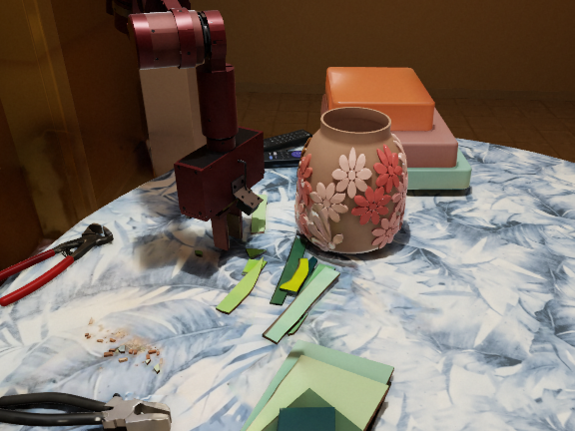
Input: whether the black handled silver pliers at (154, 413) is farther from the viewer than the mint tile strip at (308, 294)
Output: No
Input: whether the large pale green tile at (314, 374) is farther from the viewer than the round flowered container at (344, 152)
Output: No
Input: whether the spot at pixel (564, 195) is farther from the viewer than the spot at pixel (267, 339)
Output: Yes
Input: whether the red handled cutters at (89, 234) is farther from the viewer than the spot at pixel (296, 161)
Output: No
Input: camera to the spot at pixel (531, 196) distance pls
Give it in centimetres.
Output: 91.9
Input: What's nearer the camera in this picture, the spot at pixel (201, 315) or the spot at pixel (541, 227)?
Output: spot at pixel (201, 315)
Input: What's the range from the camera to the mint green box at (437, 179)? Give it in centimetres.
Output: 89.9
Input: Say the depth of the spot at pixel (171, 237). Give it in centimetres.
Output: 81.4
